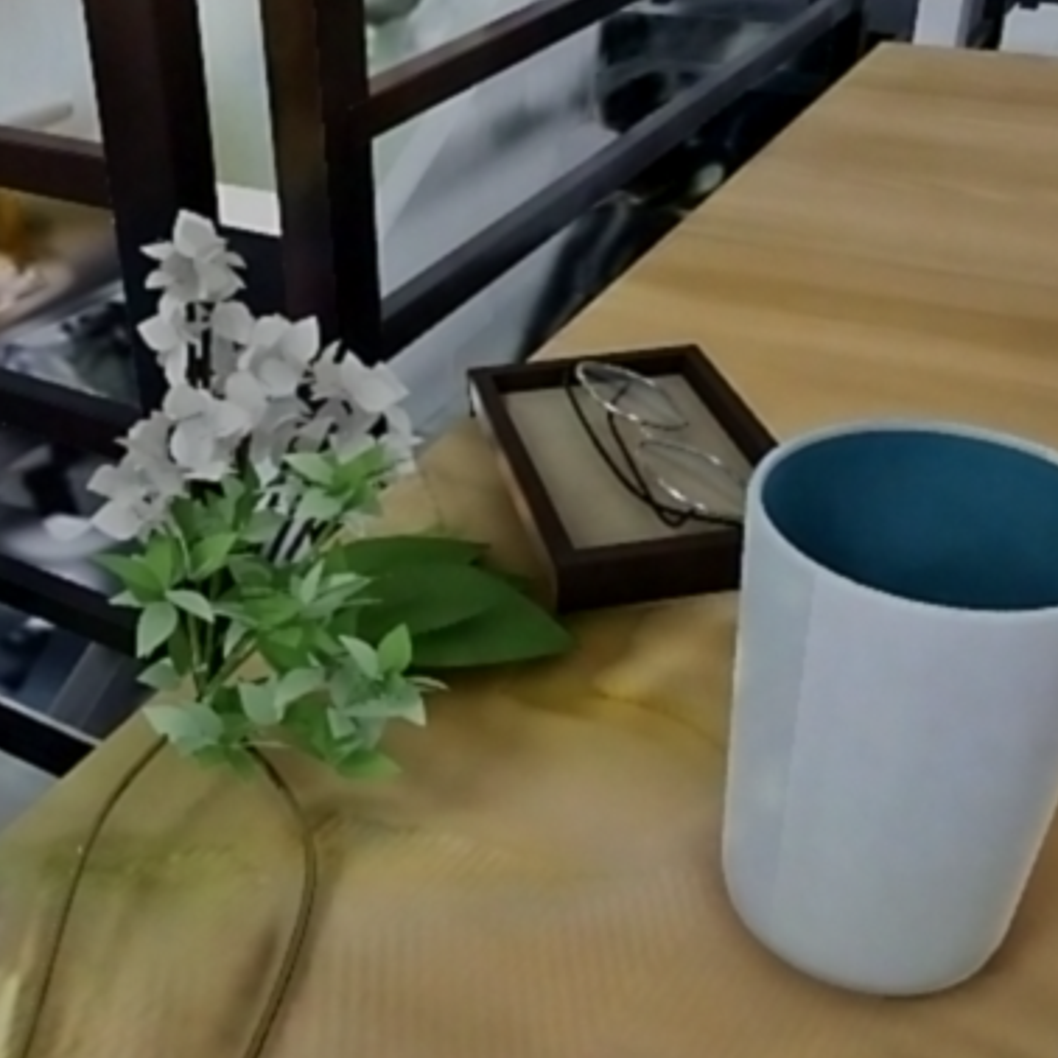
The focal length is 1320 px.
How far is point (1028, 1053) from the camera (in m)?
0.297
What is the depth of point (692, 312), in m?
0.651
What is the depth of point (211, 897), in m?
0.343
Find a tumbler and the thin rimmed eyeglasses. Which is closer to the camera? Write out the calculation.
Tumbler: pixel (843, 818), depth ~ 28.4 cm
Thin rimmed eyeglasses: pixel (712, 480), depth ~ 47.0 cm
Depths: 28.4 < 47.0
Answer: tumbler
